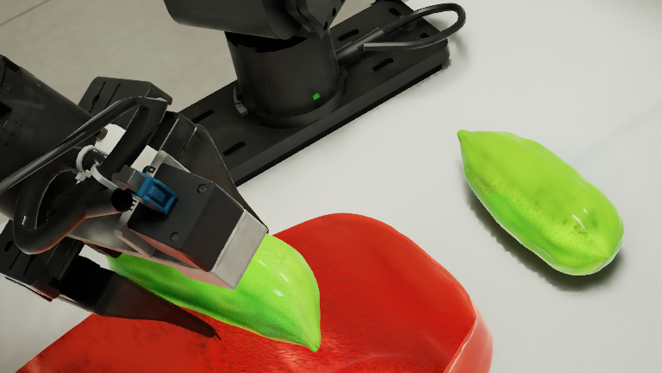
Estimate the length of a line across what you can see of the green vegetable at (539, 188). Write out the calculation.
Physical span ~ 5.0 cm
Endpoints: (506, 231), (563, 159)
Apparent span = sqrt((563 - 506)**2 + (231 - 159)**2) = 92 px
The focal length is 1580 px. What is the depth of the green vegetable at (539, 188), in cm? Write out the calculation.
Depth = focal length * physical span / apparent span = 1580 * 5.0 / 92 = 85.9 cm
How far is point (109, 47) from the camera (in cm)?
230.6
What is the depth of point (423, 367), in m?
0.83
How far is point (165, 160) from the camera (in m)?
0.62
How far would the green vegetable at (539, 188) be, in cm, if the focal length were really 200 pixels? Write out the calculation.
Depth = focal length * physical span / apparent span = 200 * 5.0 / 92 = 10.9 cm
